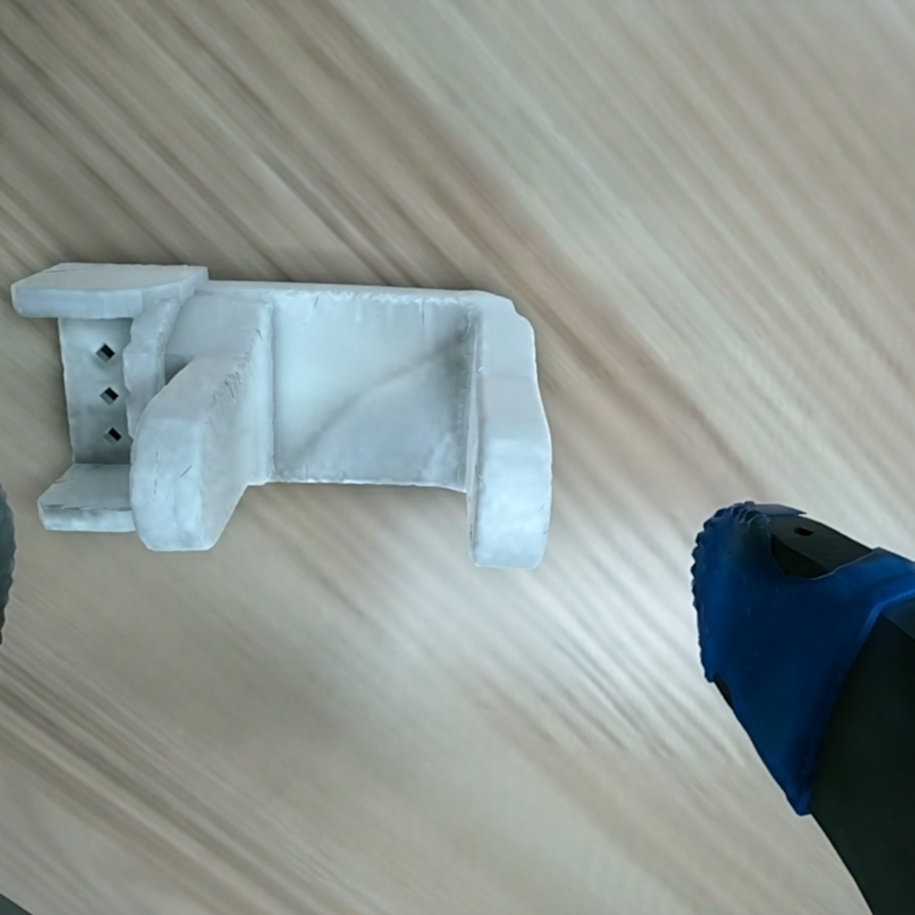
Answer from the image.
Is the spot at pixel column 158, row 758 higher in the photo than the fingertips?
no
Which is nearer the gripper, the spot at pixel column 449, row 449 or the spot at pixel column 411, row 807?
the spot at pixel column 449, row 449
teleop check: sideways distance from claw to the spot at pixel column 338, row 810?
left: 0.6 in
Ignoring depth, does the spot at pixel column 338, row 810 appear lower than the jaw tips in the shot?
yes
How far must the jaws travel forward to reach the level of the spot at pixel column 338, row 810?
1.6 in
